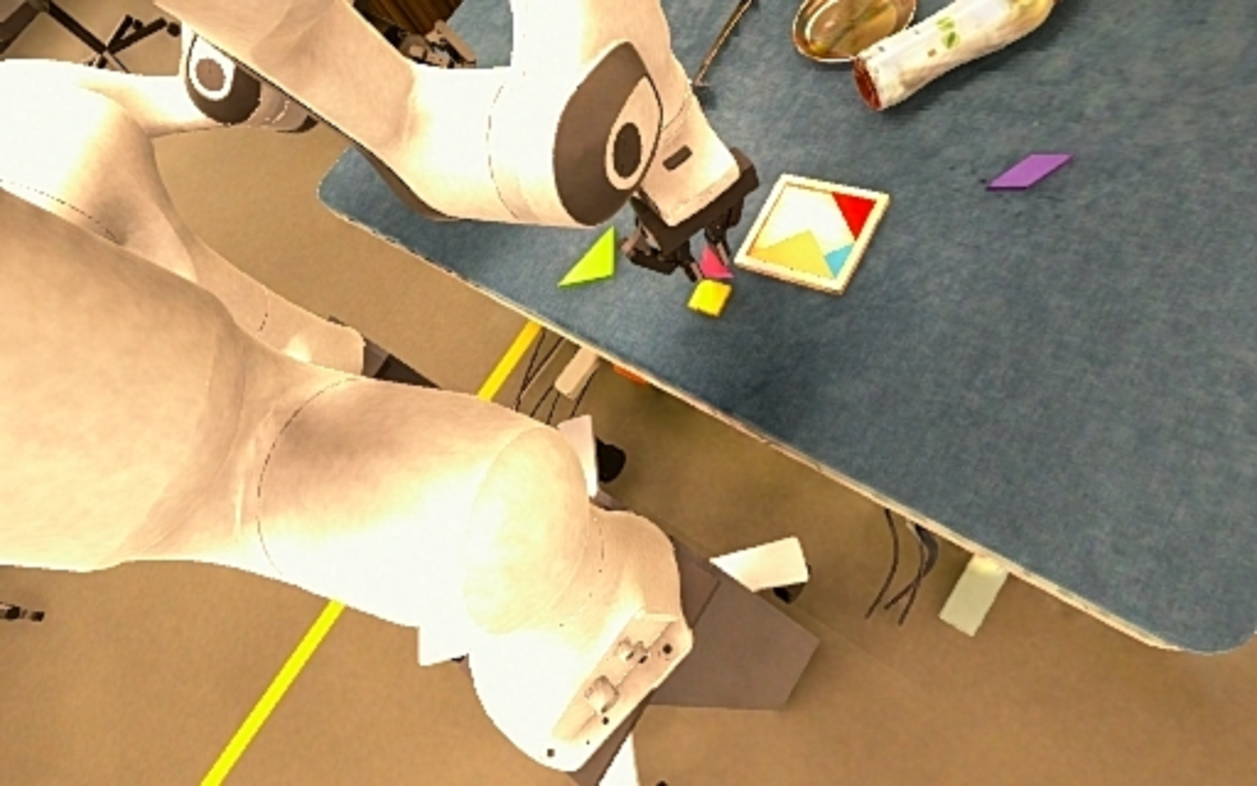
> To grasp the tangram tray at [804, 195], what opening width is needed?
118 millimeters
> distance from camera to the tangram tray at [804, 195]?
732 millimeters
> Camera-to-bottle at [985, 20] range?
675 millimeters
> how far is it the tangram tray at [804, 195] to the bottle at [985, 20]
231 millimeters
